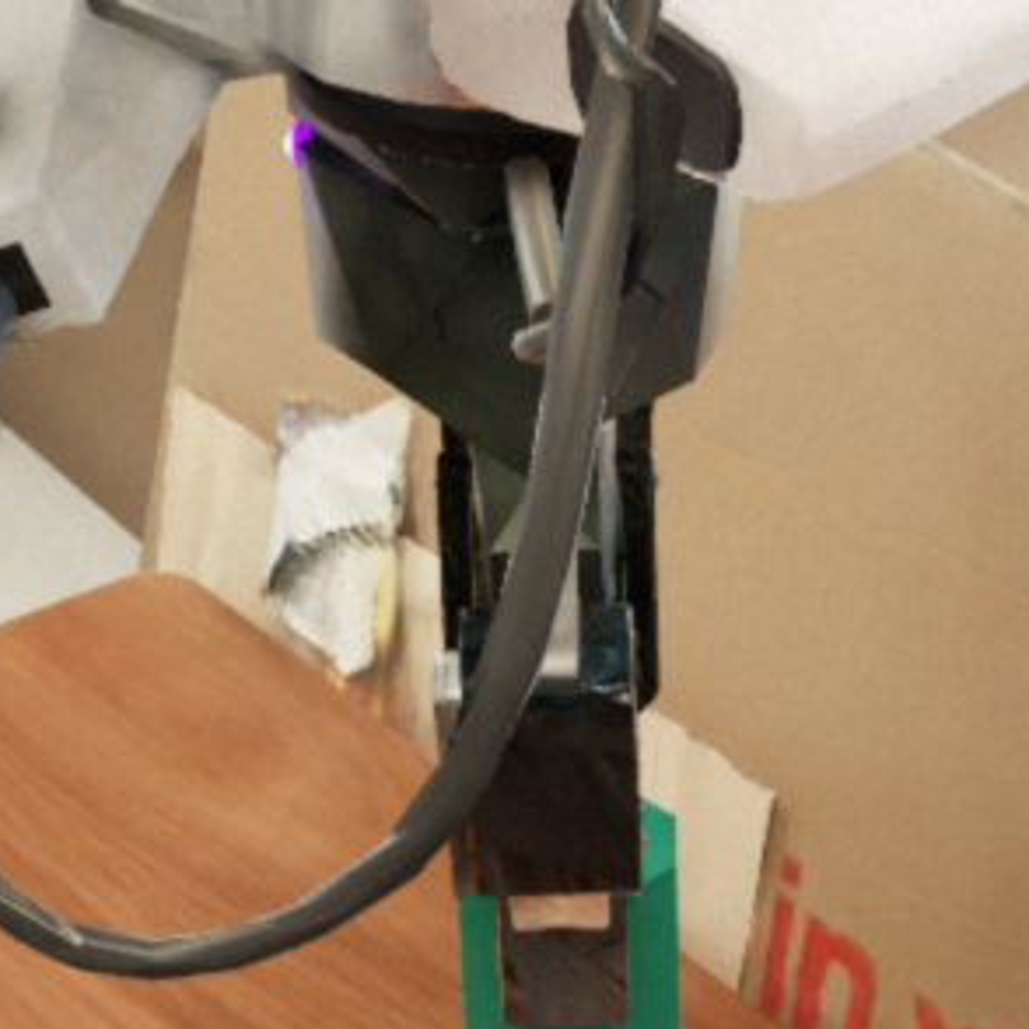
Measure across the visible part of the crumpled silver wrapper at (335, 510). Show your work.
Real span ≈ 5.1 cm
Edge pixels: (320, 647), (346, 413)
Span in pixels = √((346 − 320)² + (647 − 413)²) = 235 px
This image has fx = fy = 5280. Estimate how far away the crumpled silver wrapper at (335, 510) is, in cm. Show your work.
Distance = focal length × real span / span in pixels = 5280 × 5.1 / 235 = 114.6 cm
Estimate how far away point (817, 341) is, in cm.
99.7
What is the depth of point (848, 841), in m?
1.01
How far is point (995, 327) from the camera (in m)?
0.95
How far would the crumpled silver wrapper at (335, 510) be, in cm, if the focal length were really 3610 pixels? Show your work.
Distance = focal length × real span / span in pixels = 3610 × 5.1 / 235 = 78.3 cm
